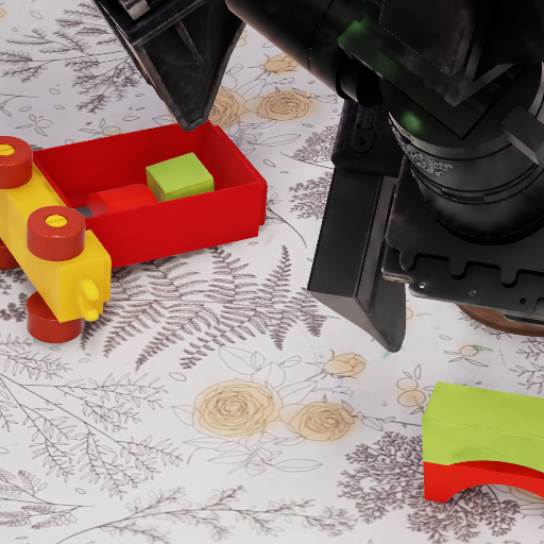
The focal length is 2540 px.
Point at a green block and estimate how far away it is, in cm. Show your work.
Location: (527, 423)
Opposite edges: (510, 463), (521, 395)
Span in the image = √((521 − 510)² + (463 − 395)²) = 69 px
Physical span ≈ 3.0 cm
Distance from the camera = focal length × physical span ÷ span in the image = 2540 × 3.0 ÷ 69 = 110.4 cm
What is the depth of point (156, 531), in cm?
109.8
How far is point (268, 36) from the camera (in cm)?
91.3
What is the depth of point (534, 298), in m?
0.965
